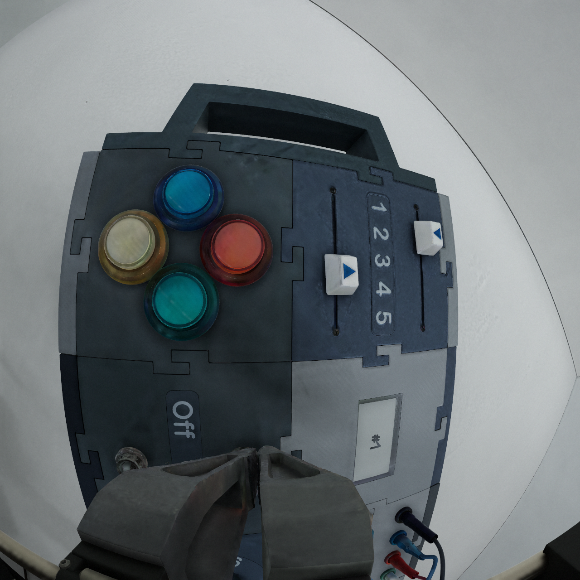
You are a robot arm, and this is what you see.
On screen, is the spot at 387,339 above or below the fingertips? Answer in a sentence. In the 2D image, the spot at 387,339 is above the fingertips.
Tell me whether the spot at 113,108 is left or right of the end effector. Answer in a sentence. The side of the gripper that the spot at 113,108 is on is the left.
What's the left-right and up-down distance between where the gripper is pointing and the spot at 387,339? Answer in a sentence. The alignment correction needed for the spot at 387,339 in the gripper's own frame is 6.4 cm right and 5.0 cm up.
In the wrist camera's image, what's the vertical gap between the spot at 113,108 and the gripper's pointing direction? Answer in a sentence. For the arm to point straight at the spot at 113,108, its up/down shift in the gripper's own frame is 24.3 cm up.
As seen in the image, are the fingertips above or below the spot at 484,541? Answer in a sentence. The fingertips appear above the spot at 484,541 in the image.
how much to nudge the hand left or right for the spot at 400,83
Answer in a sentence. I need to move sideways to line up with the spot at 400,83, and the move is 15.6 cm right.
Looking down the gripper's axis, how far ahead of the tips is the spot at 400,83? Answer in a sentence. In the pointing direction, the distance still to close between the jaws and the spot at 400,83 is 15.6 cm.
